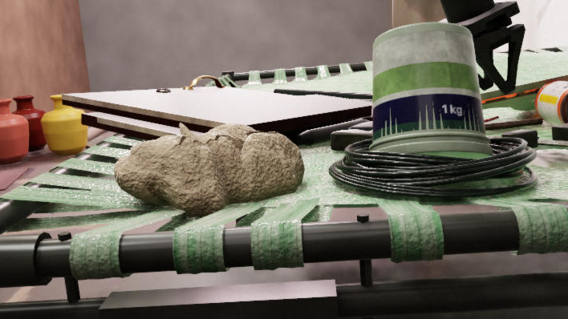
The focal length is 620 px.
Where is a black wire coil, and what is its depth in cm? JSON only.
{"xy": [379, 173], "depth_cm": 52.8}
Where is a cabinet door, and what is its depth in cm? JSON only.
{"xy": [294, 114], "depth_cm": 85.7}
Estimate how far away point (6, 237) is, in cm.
38.9
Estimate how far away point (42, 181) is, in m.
0.566
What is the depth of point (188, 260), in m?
0.374
